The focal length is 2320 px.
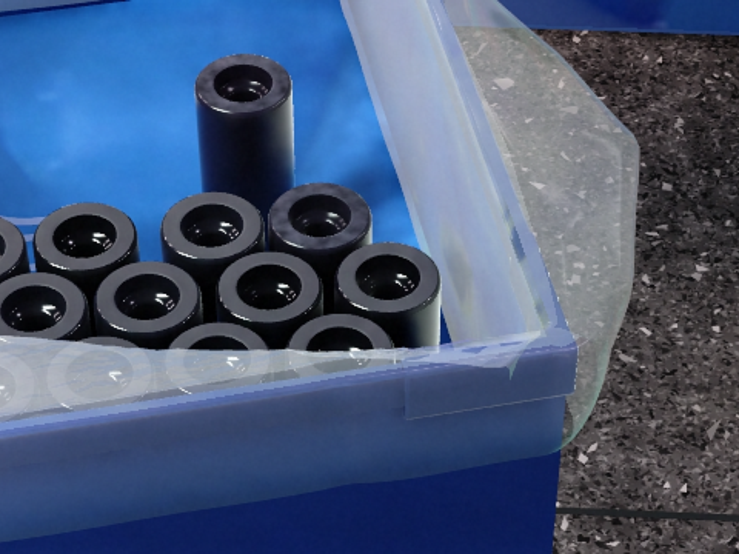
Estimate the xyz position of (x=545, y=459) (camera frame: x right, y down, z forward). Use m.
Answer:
(0.081, 0.084, 1.069)

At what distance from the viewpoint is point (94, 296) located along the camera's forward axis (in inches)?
44.02

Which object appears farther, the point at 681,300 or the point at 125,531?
the point at 681,300

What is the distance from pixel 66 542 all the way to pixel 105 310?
0.124 m

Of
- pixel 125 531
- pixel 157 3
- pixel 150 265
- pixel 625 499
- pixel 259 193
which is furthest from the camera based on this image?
pixel 625 499

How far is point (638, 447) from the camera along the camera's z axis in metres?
2.154

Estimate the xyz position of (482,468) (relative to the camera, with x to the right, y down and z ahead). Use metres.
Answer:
(0.052, 0.088, 1.065)

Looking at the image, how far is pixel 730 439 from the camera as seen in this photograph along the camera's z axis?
7.091 ft

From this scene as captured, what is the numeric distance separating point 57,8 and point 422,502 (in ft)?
1.712

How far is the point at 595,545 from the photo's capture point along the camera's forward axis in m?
2.071

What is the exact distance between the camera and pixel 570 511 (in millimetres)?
2098

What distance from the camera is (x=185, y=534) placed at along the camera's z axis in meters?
1.054

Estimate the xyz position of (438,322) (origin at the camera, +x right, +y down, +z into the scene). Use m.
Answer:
(0.034, 0.022, 1.137)

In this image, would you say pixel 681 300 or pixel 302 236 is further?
pixel 681 300

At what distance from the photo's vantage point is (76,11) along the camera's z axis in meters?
1.457

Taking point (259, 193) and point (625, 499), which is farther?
point (625, 499)

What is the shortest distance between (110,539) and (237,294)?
142mm

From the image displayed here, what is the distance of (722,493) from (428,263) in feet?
3.428

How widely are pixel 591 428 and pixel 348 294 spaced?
1084 mm

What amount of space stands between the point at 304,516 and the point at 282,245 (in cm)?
15.2

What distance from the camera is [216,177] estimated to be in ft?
4.104

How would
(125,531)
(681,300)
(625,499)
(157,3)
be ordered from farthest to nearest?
(681,300)
(625,499)
(157,3)
(125,531)

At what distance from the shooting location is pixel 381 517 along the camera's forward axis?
1.074 metres
